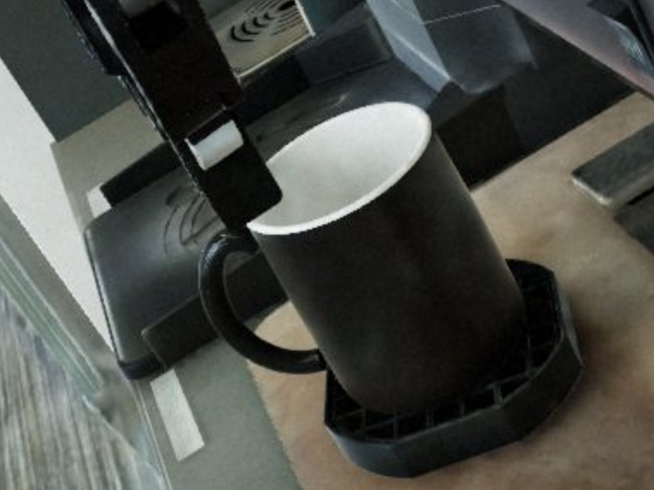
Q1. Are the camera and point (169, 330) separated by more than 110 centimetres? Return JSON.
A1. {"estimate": false}

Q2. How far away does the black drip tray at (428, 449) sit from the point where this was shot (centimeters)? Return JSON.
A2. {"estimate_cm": 52}

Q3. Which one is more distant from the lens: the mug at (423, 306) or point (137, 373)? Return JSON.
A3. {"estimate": "point (137, 373)"}

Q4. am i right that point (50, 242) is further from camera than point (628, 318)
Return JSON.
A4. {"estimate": true}

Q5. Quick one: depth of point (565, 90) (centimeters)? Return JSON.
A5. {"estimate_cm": 69}

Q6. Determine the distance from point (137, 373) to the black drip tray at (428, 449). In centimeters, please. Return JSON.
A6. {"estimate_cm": 23}

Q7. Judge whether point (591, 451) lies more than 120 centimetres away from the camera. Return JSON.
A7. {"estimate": false}

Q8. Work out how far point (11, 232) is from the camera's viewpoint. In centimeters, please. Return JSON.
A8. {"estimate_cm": 225}

